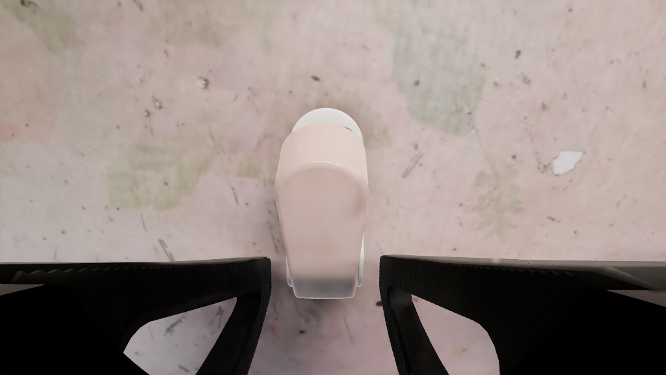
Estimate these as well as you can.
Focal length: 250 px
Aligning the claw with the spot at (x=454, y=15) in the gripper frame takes 44mm to the right and 90mm up.
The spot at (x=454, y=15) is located 101mm from the end effector's fingertips.
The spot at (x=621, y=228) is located 133mm from the end effector's fingertips.
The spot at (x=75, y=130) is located 112mm from the end effector's fingertips.
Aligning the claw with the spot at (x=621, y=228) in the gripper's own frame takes 130mm to the right and 11mm up.
